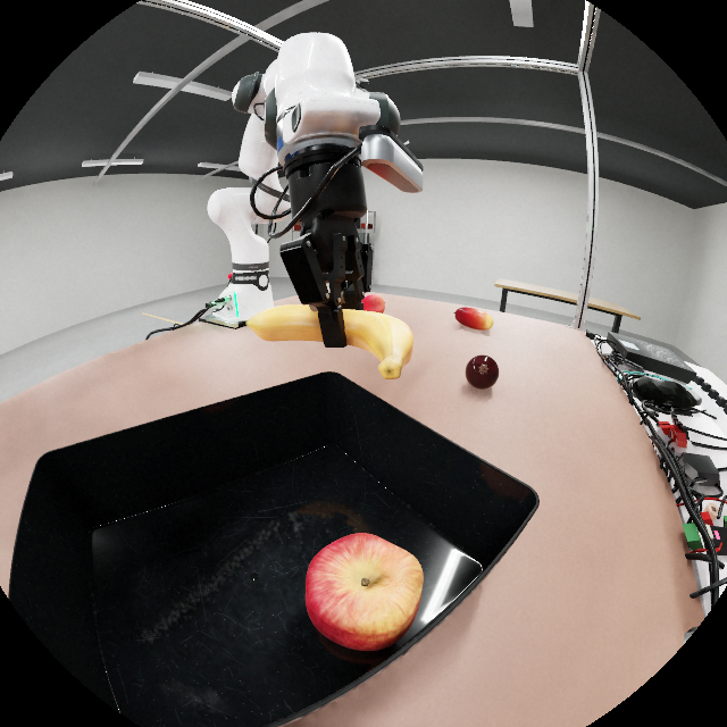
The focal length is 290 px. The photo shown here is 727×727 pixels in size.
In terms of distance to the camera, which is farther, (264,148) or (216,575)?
(264,148)

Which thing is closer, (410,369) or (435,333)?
(410,369)

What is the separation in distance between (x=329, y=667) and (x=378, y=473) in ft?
0.629

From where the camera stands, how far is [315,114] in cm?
16.2

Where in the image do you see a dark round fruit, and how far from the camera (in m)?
[478, 378], 0.455 m

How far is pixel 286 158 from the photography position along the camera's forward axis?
0.757 feet

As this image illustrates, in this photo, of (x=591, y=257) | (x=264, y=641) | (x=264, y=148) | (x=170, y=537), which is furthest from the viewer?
(x=591, y=257)

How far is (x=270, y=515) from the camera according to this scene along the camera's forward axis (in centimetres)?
23.8

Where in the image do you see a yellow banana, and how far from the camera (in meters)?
[375,333], 0.243 meters

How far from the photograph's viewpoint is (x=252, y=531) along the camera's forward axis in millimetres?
218

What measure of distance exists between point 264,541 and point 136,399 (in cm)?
38.2

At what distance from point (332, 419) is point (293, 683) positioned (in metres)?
0.266

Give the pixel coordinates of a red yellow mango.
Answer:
(481, 317)

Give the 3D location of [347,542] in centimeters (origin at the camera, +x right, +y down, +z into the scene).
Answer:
(-1.0, 10.6, 15.1)

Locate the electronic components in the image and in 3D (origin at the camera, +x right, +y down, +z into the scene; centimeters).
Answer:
(675, 429), at (48.0, 10.2, 25.9)

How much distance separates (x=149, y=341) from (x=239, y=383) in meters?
0.458

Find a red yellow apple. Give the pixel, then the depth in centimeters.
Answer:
(379, 583), 12.9 centimeters

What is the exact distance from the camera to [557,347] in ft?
2.401

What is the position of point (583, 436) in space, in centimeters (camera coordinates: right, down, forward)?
(33.1, 11.0, 34.7)

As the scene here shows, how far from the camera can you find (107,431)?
0.318 m

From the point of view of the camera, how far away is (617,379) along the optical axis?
518 mm

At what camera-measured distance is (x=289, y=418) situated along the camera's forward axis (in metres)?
0.295
